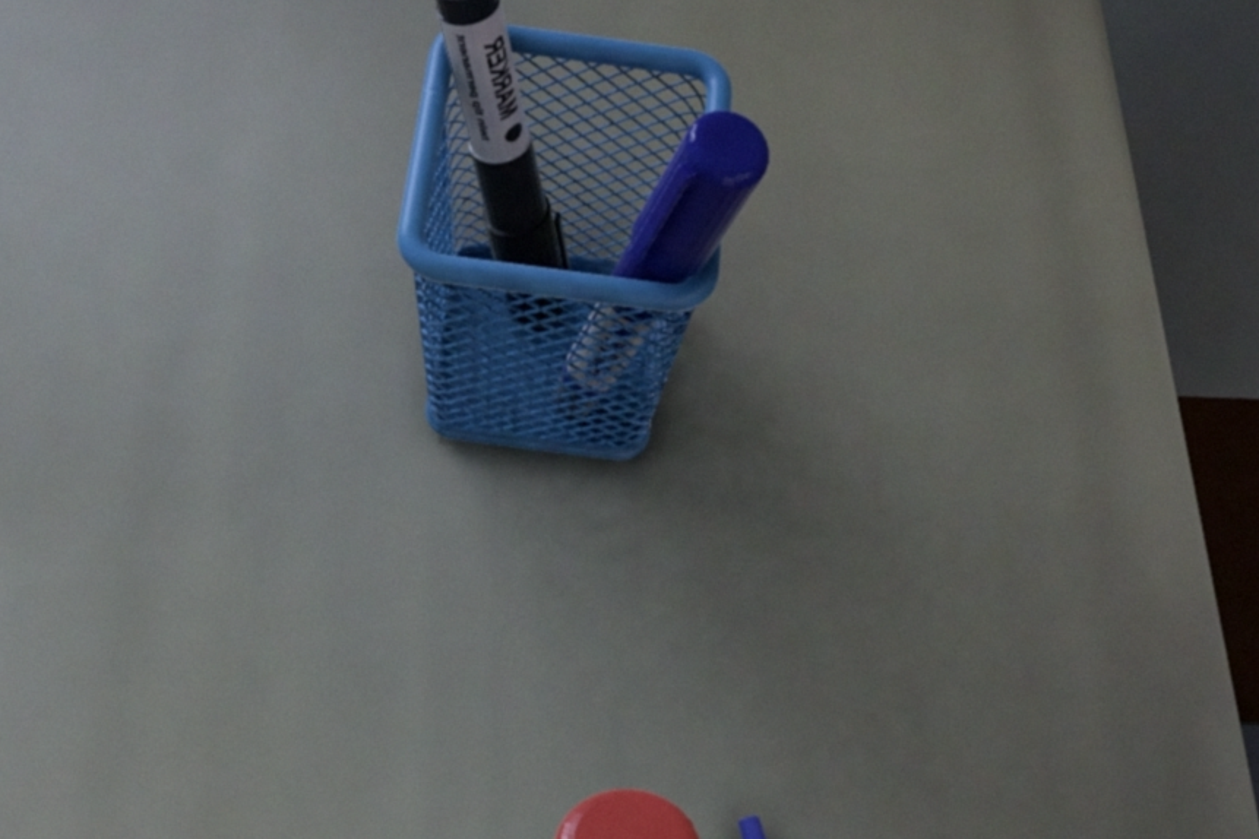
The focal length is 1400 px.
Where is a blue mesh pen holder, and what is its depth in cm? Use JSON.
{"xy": [506, 361], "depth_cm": 43.2}
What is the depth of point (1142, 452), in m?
0.44
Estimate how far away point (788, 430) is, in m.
0.43
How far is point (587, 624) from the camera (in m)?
0.41
